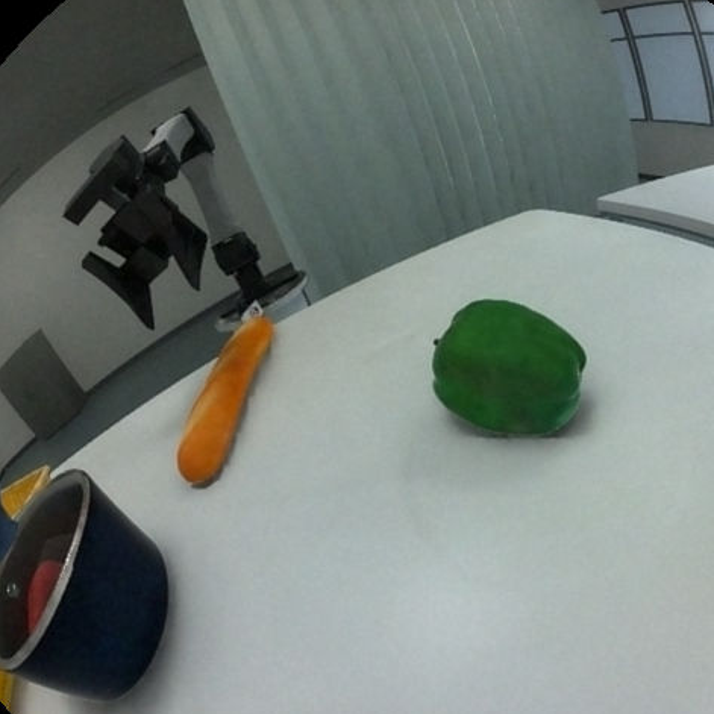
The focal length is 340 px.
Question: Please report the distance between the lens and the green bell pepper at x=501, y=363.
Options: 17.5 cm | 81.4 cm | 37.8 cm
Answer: 17.5 cm

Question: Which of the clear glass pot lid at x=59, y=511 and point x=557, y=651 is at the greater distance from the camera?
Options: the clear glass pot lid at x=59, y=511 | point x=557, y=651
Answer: the clear glass pot lid at x=59, y=511

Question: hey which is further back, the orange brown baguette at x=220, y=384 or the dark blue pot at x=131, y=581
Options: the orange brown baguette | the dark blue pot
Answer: the orange brown baguette

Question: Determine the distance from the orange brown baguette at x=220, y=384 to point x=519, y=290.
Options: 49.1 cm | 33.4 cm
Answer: 33.4 cm

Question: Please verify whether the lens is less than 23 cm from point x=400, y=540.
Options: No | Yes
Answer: Yes

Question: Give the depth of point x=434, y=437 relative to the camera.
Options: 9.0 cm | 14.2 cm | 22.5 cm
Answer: 22.5 cm

